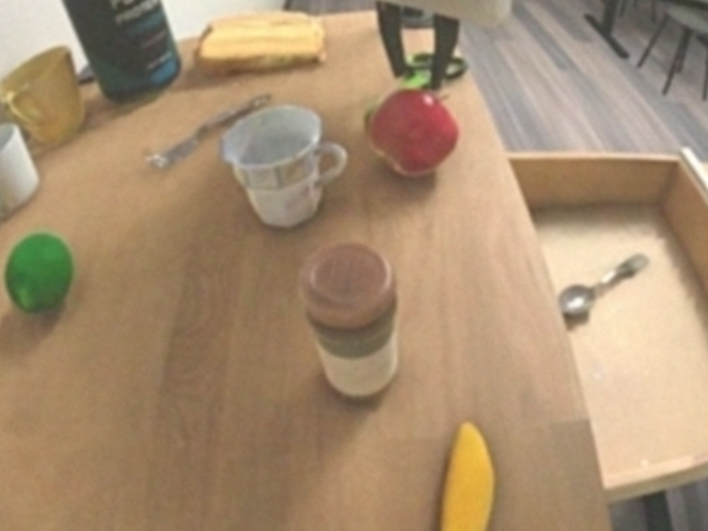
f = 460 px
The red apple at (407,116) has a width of 8.0 centimeters.
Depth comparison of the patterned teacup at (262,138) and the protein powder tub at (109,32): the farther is the protein powder tub.
